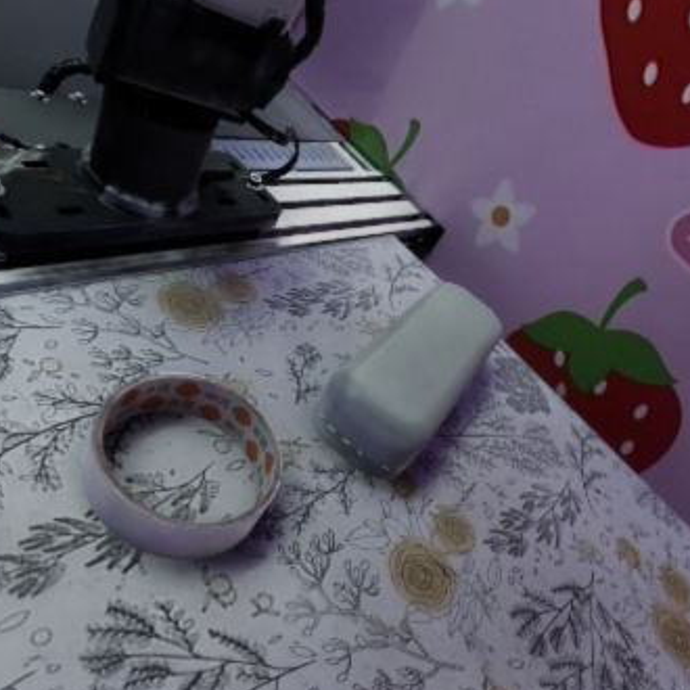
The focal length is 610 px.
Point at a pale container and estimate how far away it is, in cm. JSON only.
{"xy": [442, 337], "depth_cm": 39.4}
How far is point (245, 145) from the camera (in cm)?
52.8
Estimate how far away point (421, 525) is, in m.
0.332
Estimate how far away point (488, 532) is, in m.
0.353
